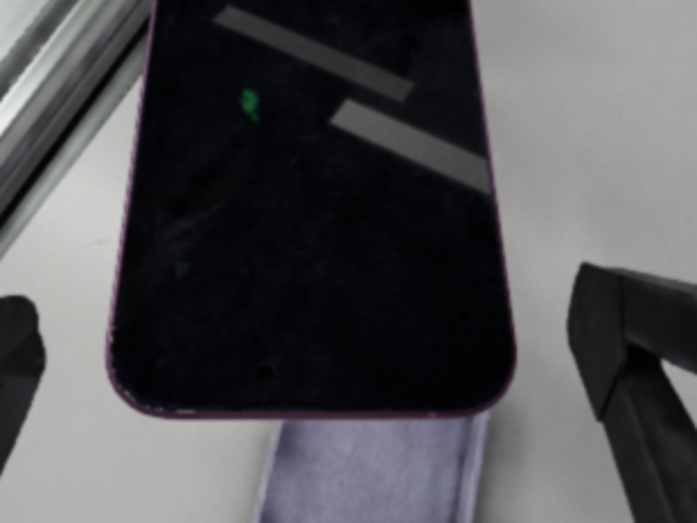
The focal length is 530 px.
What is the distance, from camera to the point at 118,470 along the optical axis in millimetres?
197

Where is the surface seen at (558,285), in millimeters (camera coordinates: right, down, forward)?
(84, 9, 221)

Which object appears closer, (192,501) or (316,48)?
(316,48)

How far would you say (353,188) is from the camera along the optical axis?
0.10 m

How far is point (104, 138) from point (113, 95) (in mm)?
33

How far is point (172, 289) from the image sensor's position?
0.09 m

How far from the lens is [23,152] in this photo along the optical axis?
215 mm

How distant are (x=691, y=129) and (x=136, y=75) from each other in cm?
24.8

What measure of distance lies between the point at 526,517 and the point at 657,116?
6.88 inches

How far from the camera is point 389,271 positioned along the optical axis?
9.7 centimetres

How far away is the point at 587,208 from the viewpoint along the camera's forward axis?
22.6 cm

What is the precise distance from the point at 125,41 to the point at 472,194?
0.20 m

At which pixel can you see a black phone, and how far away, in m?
(260, 43), 0.110 m

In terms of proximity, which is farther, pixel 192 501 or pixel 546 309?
pixel 546 309

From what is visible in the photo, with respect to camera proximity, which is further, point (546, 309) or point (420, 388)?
point (546, 309)

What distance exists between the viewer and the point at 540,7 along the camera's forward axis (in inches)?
9.34

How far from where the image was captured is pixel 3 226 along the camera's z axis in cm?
22.2

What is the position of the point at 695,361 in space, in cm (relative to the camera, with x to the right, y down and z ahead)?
(4.3, 1.2, 6.9)
